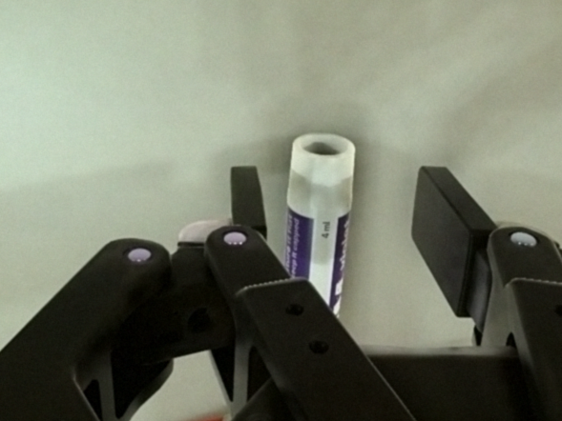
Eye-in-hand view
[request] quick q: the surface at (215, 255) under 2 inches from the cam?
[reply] No
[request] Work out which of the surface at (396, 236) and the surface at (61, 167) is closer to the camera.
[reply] The surface at (61, 167)
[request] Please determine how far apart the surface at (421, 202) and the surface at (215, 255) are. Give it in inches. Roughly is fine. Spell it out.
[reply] Three inches
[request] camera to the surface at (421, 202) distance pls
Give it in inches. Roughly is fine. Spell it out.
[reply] Seven inches
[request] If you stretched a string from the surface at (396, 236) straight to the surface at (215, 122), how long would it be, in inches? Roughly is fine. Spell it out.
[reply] Three inches
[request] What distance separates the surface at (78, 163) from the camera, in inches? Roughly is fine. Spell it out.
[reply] Seven inches
